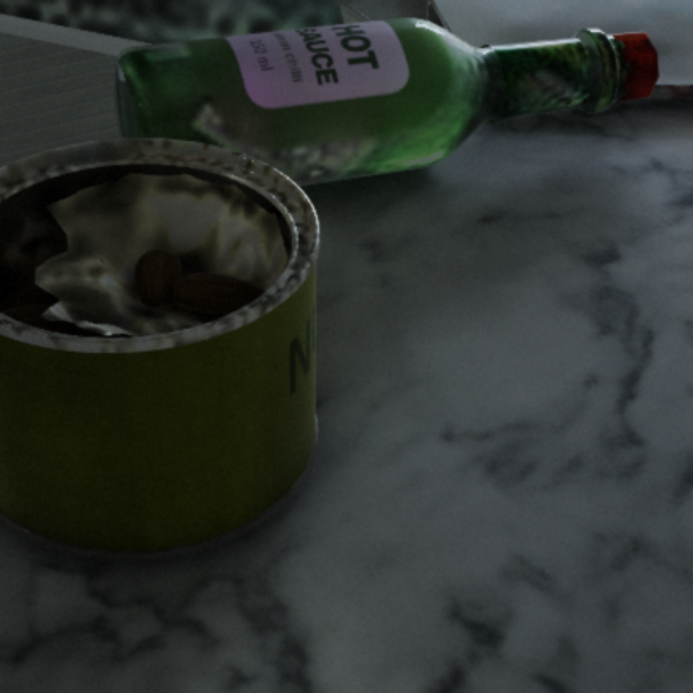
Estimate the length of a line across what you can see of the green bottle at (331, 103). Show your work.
True span ≈ 17.1 cm
Edge pixels: (118, 126), (630, 72)
Span in pixels = sqrt((630 - 118)^2 + (126 - 72)^2) = 515 px
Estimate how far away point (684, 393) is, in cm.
35.6
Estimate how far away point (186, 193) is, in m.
0.323
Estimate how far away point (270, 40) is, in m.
0.402
